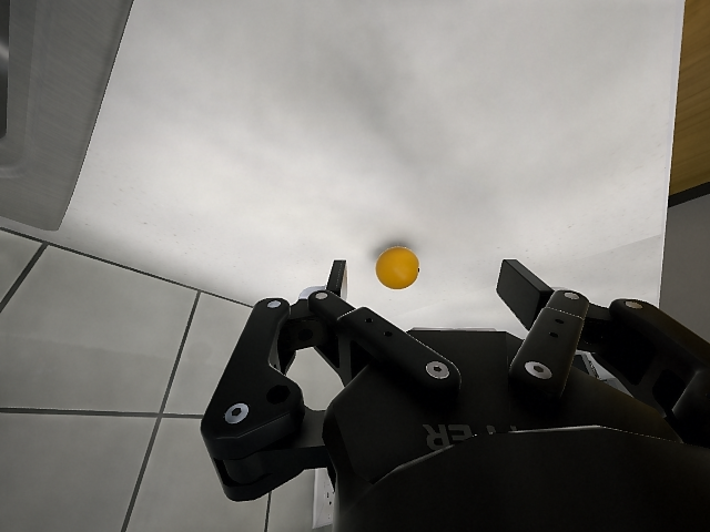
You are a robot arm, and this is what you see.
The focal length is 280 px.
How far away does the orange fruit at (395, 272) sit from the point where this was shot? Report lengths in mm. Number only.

359

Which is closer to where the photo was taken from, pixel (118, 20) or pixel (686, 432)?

pixel (686, 432)

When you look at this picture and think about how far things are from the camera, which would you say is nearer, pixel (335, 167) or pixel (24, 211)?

pixel (335, 167)

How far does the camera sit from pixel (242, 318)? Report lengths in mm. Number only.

545

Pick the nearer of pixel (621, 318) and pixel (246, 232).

pixel (621, 318)

